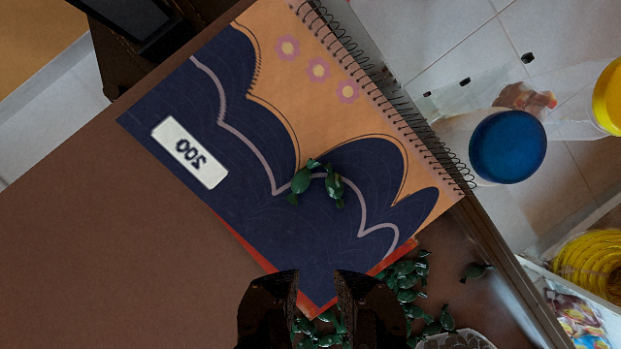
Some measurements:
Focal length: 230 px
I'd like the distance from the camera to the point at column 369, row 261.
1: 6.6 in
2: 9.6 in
2

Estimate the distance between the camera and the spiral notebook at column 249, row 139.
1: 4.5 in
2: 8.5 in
2

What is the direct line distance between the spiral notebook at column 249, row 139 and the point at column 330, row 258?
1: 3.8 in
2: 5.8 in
2

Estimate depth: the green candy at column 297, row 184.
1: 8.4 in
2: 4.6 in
1

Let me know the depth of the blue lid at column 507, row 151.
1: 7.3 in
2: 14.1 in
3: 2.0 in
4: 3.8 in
2

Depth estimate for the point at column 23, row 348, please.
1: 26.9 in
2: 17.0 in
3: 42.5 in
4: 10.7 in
4

